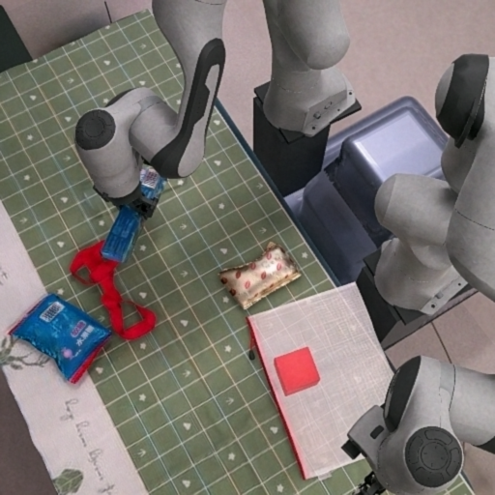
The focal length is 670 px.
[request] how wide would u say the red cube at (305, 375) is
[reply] The breadth of the red cube at (305, 375) is about 8 centimeters.
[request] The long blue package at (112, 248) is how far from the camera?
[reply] In camera coordinates, the long blue package at (112, 248) has a depth of 136 centimeters.
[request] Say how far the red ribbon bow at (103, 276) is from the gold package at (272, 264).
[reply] The straight-line distance between the red ribbon bow at (103, 276) and the gold package at (272, 264) is 36 centimeters.
